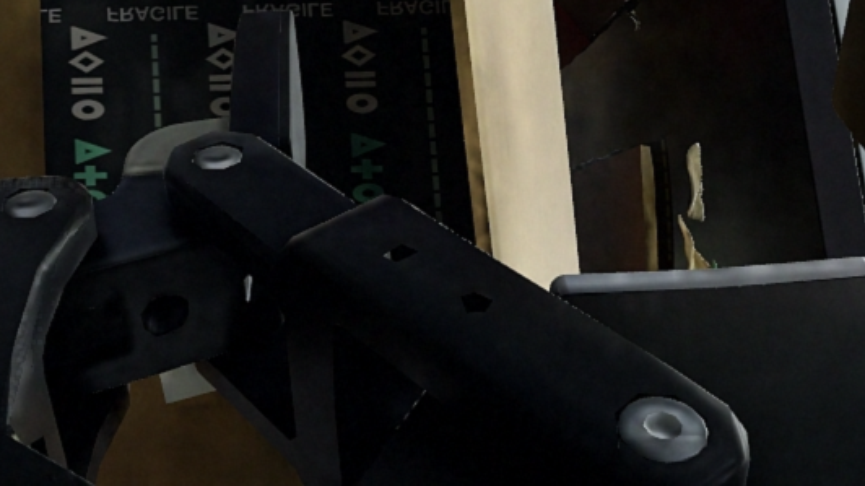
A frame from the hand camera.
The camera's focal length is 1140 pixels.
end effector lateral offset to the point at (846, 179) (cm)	right 14
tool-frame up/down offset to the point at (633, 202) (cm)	down 8
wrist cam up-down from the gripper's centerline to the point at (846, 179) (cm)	down 13
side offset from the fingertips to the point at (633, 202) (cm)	right 4
